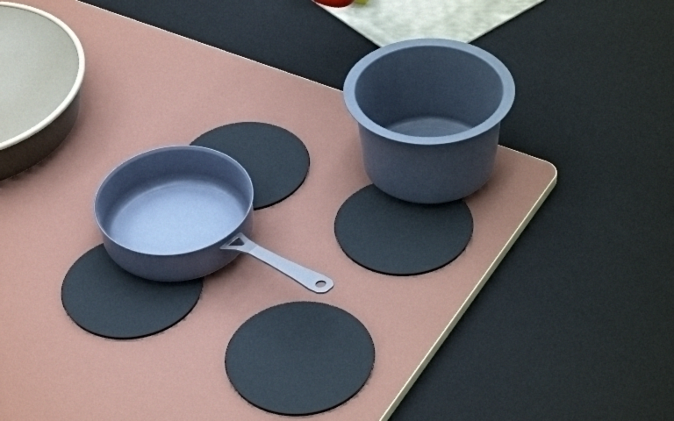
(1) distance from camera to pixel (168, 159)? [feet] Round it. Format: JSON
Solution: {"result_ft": 4}
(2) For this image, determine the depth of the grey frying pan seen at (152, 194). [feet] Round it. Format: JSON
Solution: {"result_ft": 4}
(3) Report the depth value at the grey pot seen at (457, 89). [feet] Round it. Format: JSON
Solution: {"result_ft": 4}
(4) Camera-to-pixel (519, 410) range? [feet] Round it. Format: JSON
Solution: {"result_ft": 4}
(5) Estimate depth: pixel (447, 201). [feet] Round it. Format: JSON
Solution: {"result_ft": 4}
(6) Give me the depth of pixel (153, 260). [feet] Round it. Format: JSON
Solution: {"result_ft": 4}
